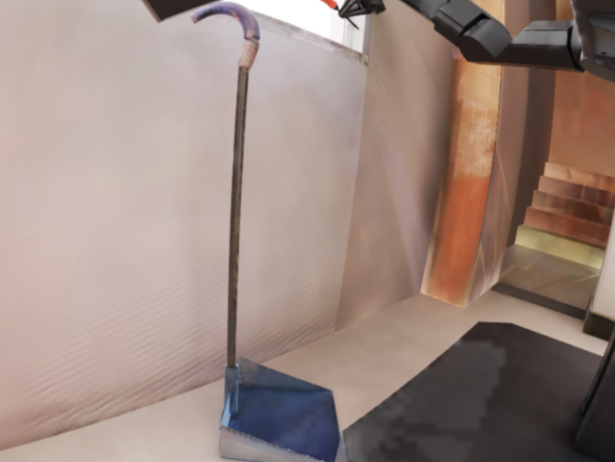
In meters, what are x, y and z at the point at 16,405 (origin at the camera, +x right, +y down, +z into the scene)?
(-0.509, 0.304, 0.507)

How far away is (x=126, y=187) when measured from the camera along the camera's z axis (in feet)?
2.01

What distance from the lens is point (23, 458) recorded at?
488mm

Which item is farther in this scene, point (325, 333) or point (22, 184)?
point (325, 333)

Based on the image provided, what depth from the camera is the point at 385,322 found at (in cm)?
130.9

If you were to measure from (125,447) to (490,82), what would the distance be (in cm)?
162.0

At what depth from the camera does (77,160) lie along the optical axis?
53.6cm

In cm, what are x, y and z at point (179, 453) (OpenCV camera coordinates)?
(-23.2, 40.8, 61.3)

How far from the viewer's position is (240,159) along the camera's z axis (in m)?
0.61

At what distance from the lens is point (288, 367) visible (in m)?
0.97

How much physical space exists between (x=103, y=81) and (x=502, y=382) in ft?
2.59

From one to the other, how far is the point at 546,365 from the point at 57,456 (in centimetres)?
90.2

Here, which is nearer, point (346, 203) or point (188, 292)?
point (188, 292)

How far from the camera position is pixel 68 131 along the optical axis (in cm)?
51.4

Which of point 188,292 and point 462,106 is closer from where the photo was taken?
point 188,292

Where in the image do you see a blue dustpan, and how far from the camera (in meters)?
(255, 408), 0.783 meters

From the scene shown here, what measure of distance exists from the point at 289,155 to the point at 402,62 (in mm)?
575

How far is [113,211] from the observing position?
0.60 meters
